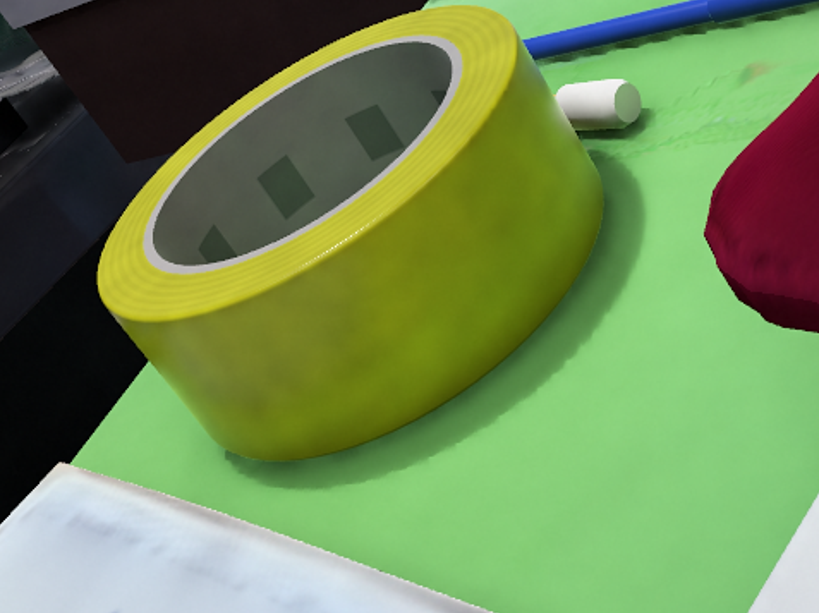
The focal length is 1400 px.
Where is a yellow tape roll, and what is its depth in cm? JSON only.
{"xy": [263, 301], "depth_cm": 26.7}
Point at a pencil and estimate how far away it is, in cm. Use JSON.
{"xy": [584, 102], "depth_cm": 33.3}
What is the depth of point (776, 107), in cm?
30.6
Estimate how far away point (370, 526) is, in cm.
26.1
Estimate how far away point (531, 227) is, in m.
0.282
